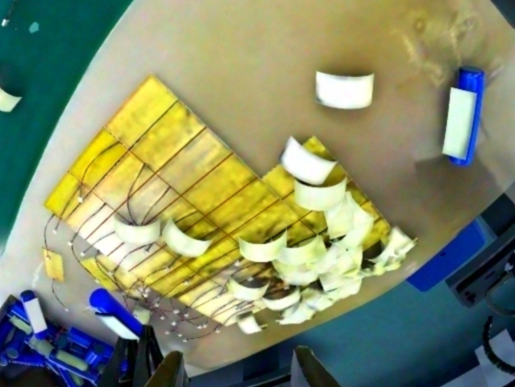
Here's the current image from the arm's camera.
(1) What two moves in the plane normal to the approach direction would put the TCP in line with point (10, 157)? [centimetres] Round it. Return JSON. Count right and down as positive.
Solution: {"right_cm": -19, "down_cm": -3}
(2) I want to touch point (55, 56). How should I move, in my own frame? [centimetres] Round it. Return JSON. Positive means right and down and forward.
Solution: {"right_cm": -12, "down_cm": -10, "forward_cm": 12}
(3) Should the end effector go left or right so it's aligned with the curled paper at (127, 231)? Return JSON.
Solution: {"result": "left"}
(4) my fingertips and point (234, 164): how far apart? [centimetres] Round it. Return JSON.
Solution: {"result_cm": 13}
